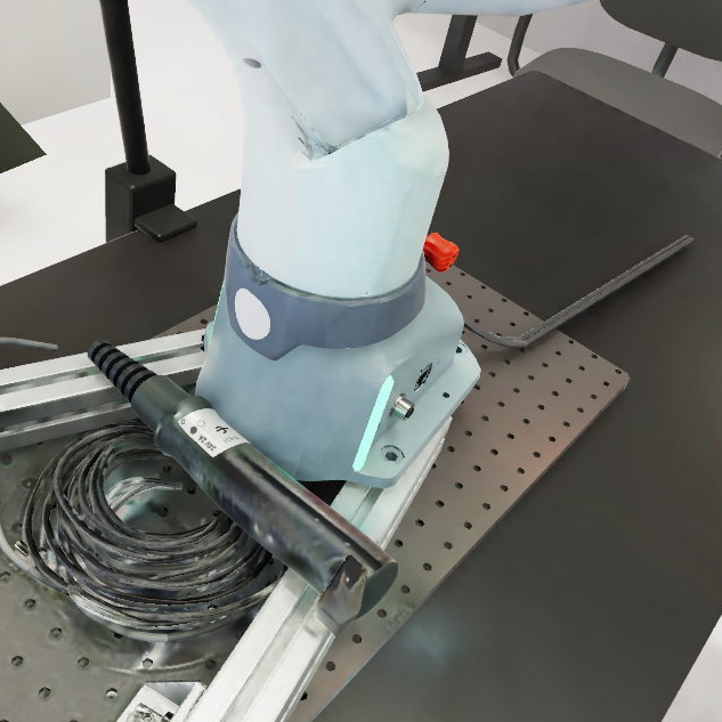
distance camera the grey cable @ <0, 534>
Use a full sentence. The range from the camera to the grey cable @ <0, 534> is 49.8 cm.
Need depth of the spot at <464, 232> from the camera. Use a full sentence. As far as I can tell, the spot at <464, 232> is 90.4 cm from the camera.
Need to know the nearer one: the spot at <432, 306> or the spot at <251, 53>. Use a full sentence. Of the spot at <432, 306> and the spot at <251, 53>, the one in front from the camera's view is the spot at <251, 53>.
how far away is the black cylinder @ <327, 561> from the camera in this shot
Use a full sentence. The depth of the black cylinder @ <327, 561> is 45.2 cm.
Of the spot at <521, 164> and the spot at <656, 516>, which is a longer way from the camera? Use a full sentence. Given the spot at <521, 164> and the spot at <656, 516>, the farther one from the lens is the spot at <521, 164>.
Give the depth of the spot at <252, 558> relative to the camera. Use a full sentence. As far as I can tell, the spot at <252, 558> is 49.8 cm from the camera.
